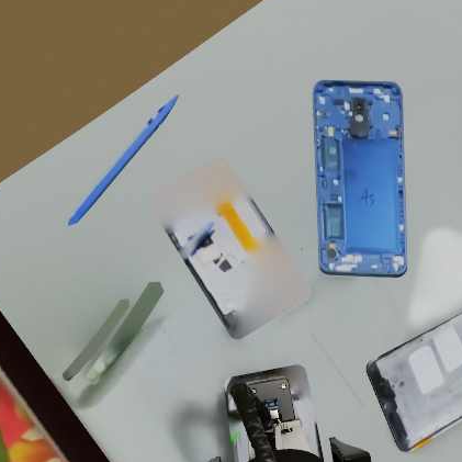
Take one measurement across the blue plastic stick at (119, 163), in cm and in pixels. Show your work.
Actual size ≈ 15.5 cm
Edges: (68, 225), (179, 93)
Size in the image = sqrt((179 - 68)^2 + (225 - 93)^2) = 172 px
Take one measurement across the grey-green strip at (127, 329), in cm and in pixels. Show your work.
Actual size ≈ 10.3 cm
Edges: (91, 383), (160, 283)
Size in the image = sqrt((160 - 91)^2 + (383 - 283)^2) = 121 px
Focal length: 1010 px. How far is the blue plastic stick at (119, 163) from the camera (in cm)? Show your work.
Depth = focal length * actual size / size in the image = 1010 * 15.5 / 172 = 91.0 cm
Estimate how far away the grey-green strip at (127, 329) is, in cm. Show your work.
Depth = focal length * actual size / size in the image = 1010 * 10.3 / 121 = 86.0 cm
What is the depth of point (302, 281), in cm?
86.5
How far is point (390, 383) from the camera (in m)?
0.840
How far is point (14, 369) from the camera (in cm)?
106.1
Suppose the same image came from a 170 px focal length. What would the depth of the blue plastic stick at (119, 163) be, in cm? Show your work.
Depth = focal length * actual size / size in the image = 170 * 15.5 / 172 = 15.3 cm
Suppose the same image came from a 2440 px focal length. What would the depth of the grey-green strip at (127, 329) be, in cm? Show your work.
Depth = focal length * actual size / size in the image = 2440 * 10.3 / 121 = 207.7 cm
